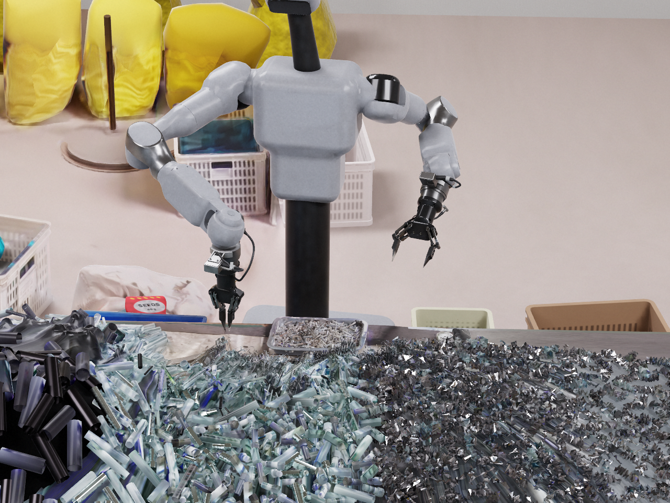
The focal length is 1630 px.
how far away is the point at (157, 171) from the camera in this shot
Use feet.

14.0

From the camera's point of view, which is nearer: the point at (528, 443) or the point at (353, 91)?

point at (528, 443)

How far is the point at (442, 365) from me, looking through this camera? Use feet.

13.3

Please compare the point at (108, 317) and the point at (14, 439) and say which is nearer to the camera.

point at (14, 439)

Compute the depth of the point at (289, 240) in camera coordinates. Use feet.

15.4

How far is the point at (353, 91) to the point at (157, 171)? Use feet.

1.9

